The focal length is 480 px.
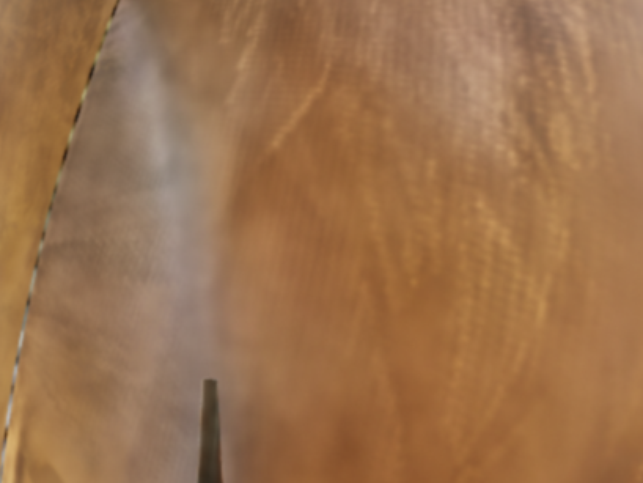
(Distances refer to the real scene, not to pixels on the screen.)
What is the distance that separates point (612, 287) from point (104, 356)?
112 mm

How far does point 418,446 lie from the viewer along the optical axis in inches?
3.09

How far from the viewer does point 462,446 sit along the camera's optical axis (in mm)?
76

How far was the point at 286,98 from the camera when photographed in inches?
4.12

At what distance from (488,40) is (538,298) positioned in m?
0.051

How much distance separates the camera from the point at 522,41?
8.7 cm

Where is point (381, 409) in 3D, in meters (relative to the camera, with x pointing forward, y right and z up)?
(0.082, 0.011, -0.029)

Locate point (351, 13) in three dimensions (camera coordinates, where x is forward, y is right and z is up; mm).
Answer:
(103, 9, 52)

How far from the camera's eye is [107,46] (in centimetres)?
13.6

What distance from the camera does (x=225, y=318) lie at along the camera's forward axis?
0.098 m

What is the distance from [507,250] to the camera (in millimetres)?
81

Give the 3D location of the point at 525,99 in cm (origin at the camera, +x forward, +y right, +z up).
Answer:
(8.5, 3.9, 2.8)

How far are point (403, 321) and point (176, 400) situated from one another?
53 millimetres

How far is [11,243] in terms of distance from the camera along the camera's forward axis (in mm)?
135

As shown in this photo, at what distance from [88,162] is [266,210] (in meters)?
0.063

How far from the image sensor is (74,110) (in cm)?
13.5

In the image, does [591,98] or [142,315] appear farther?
[142,315]

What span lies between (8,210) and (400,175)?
0.129 metres

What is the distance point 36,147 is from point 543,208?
0.484 ft
